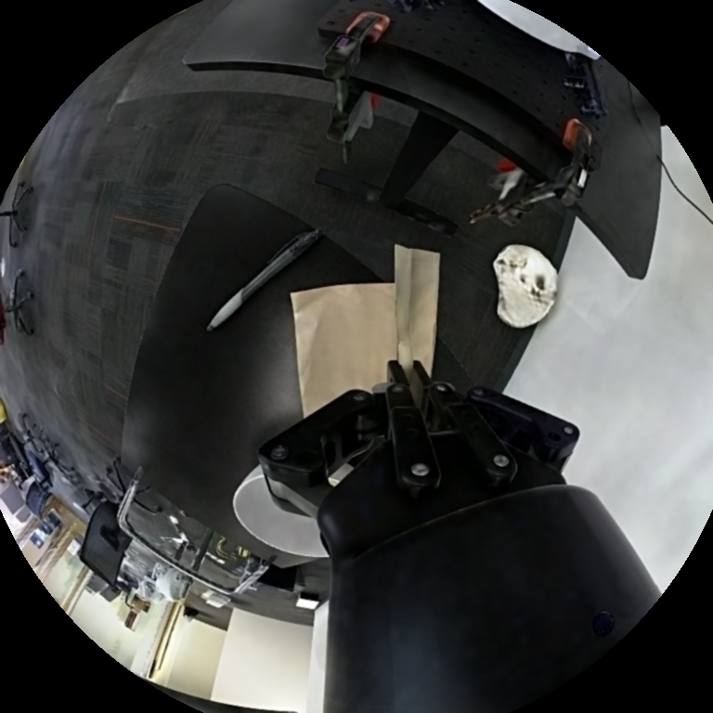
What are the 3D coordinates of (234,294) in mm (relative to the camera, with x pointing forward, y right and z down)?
(233, -117, -59)

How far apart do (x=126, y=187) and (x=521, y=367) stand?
8.037 feet

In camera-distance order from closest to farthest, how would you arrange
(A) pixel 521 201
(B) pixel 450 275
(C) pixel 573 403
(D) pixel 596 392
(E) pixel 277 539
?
(A) pixel 521 201, (E) pixel 277 539, (D) pixel 596 392, (C) pixel 573 403, (B) pixel 450 275

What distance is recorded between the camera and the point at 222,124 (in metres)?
0.867

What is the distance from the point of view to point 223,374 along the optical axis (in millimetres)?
261

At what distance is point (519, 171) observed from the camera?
0.220m

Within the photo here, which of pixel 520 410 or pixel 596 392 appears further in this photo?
pixel 596 392

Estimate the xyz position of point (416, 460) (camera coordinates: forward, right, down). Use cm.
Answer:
(7.2, 1.7, 3.0)

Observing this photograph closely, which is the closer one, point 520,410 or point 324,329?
point 520,410

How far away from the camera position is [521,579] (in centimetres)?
2.2

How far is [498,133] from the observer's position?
0.510 feet

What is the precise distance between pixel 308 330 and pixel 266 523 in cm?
26.0

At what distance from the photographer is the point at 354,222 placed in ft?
3.527

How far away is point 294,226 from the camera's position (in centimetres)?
21.3

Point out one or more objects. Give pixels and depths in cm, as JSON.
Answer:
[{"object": "brown paper", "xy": [421, 301], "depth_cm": 22.6}, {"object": "pen", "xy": [292, 252], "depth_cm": 21.2}]

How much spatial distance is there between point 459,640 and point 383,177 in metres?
1.290

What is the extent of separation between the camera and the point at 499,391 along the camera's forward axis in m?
1.287
